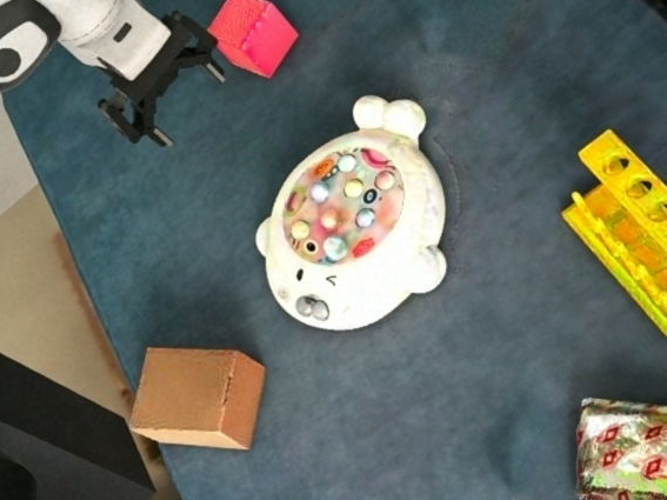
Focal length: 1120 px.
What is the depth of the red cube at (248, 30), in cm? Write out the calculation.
Real span ≈ 9.5 cm
Edges: (220, 11), (284, 54)
Span in the image = √((284 - 220)² + (54 - 11)²) = 77 px
Distance = focal length · real span / span in the image = 1120 · 9.5 / 77 = 138.2 cm
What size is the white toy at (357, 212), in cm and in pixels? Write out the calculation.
Real span ≈ 21.8 cm
Edges: (256, 236), (443, 192)
Span in the image = √((443 - 256)² + (236 - 192)²) = 192 px
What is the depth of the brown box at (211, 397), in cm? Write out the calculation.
Real span ≈ 13.1 cm
Edges: (137, 391), (259, 401)
Span in the image = √((259 - 137)² + (401 - 391)²) = 122 px
Distance = focal length · real span / span in the image = 1120 · 13.1 / 122 = 120.3 cm
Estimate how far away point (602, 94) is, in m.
1.152
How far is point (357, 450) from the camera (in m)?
1.102
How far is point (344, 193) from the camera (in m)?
1.191
